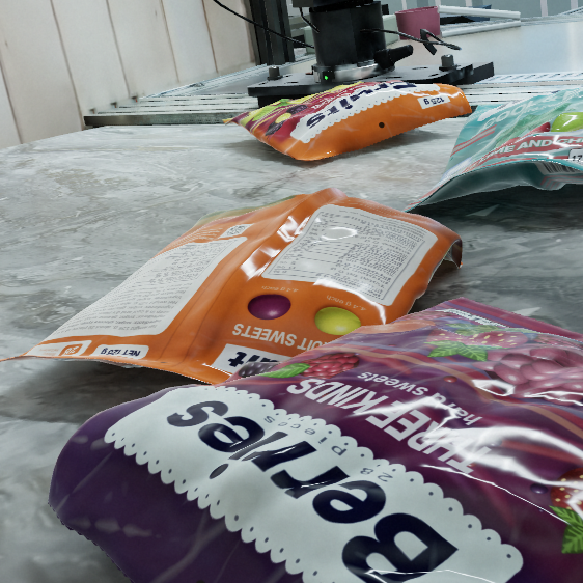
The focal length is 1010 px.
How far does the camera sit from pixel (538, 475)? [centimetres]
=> about 19.2 centimeters
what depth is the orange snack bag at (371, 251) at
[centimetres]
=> about 34.6 centimeters
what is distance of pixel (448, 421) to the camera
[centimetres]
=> about 20.8 centimeters
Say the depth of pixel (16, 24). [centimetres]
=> about 97.6 centimeters
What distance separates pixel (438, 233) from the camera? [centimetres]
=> about 36.8 centimeters
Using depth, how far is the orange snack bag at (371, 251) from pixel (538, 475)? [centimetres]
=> about 16.3 centimeters
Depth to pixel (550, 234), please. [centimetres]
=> about 41.6 centimeters
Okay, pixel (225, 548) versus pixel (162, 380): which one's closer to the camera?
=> pixel (225, 548)
